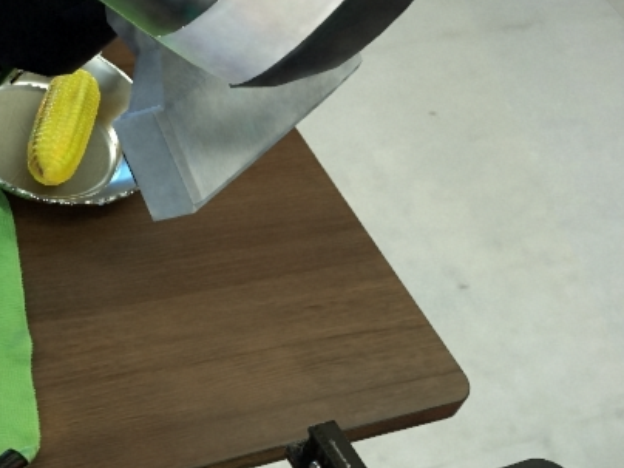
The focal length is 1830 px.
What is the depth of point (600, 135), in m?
2.51
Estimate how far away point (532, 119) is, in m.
2.48
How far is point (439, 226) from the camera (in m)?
2.26
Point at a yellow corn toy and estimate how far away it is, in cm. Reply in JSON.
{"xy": [64, 113], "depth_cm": 102.8}
